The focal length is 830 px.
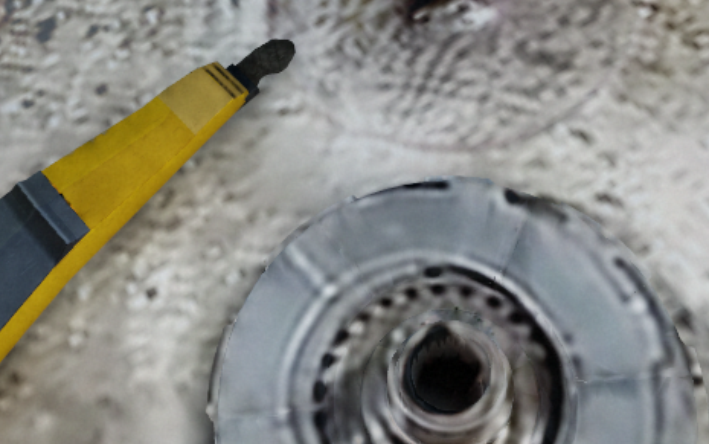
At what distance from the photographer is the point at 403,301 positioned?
18.8cm

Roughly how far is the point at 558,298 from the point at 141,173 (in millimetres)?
104

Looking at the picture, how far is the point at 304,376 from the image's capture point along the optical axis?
17.9 cm

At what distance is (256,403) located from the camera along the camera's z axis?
17.7cm

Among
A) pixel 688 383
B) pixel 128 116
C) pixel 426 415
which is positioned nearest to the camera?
pixel 426 415

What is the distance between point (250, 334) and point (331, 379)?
2.0 centimetres

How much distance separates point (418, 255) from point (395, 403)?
37 mm

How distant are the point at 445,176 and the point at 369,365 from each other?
5.0 centimetres

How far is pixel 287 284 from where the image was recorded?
0.187 meters

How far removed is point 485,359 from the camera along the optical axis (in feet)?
0.513

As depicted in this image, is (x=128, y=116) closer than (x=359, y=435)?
No

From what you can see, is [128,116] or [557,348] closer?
[557,348]

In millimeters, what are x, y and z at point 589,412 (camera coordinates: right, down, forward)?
(48, 39, 170)

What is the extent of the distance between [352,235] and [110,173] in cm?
6.3

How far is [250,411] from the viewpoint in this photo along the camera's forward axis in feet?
0.583

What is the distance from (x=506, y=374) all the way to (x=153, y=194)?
3.98 inches

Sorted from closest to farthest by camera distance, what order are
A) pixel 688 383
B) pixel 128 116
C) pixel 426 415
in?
1. pixel 426 415
2. pixel 688 383
3. pixel 128 116

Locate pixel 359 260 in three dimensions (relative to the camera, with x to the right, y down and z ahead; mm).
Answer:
(1, 9, 188)

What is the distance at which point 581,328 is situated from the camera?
17.7cm

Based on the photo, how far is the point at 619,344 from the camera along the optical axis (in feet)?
0.575

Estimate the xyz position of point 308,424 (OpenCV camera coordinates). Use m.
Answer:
(-0.010, 0.043, 0.175)

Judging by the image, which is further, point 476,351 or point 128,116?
point 128,116

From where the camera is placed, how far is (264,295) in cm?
18.7
